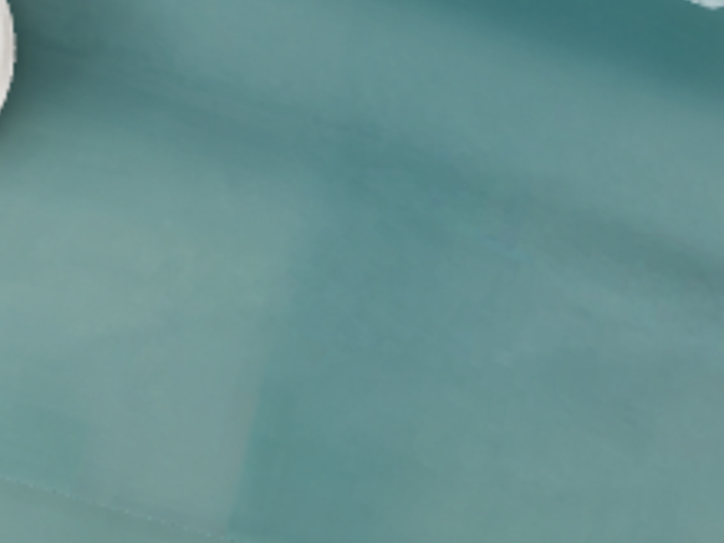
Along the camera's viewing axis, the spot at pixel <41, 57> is 346 millimeters out.
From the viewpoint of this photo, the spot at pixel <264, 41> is 364 millimeters away.
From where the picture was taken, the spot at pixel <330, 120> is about 363 millimeters away.
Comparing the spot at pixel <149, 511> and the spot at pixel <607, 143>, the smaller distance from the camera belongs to the spot at pixel <149, 511>.
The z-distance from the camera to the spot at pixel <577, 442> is 356 millimeters.
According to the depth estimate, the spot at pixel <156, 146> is 348 millimeters from the camera.
